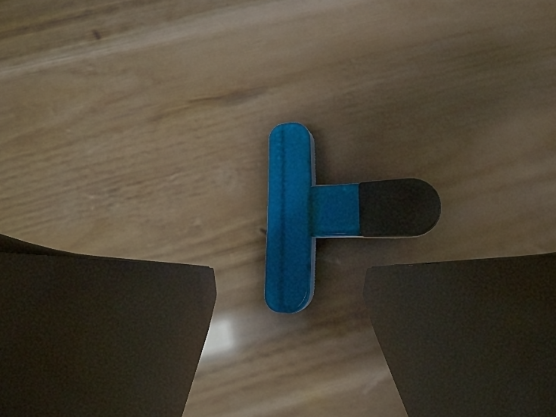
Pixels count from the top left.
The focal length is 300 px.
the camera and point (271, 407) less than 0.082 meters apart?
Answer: nope
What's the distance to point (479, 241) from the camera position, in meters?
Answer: 0.134 meters
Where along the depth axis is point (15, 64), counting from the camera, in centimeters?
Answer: 14.6 centimeters
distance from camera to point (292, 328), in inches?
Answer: 5.0 inches
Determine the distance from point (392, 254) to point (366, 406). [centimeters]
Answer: 6.2 centimeters
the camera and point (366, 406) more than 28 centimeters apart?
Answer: nope
